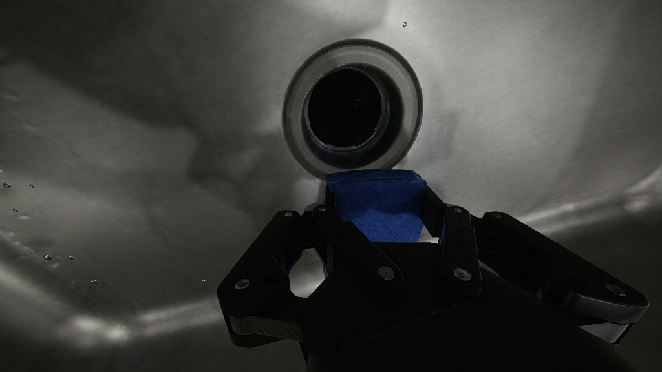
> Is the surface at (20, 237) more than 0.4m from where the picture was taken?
no
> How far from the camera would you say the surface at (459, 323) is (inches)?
1.5
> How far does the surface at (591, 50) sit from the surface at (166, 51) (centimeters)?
31.3
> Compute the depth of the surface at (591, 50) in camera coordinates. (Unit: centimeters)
16.9
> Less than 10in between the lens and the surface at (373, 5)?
yes
